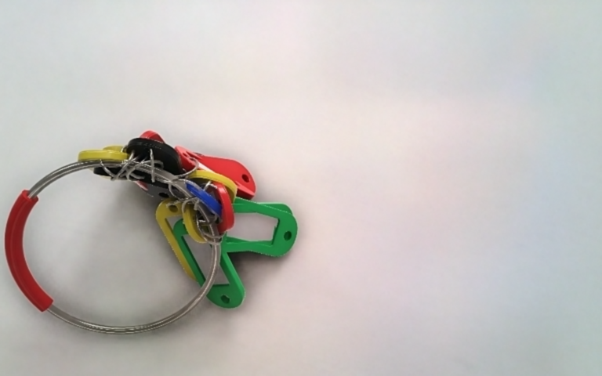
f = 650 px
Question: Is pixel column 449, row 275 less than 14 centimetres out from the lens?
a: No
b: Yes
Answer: a

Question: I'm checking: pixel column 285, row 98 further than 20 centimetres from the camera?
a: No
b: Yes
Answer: b

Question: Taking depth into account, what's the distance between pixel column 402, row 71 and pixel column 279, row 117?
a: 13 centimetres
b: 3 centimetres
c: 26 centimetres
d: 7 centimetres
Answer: d

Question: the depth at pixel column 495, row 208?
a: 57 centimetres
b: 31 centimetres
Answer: b

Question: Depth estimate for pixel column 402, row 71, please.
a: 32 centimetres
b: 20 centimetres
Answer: a

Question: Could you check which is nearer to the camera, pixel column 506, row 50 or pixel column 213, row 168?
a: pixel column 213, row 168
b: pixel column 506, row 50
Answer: a

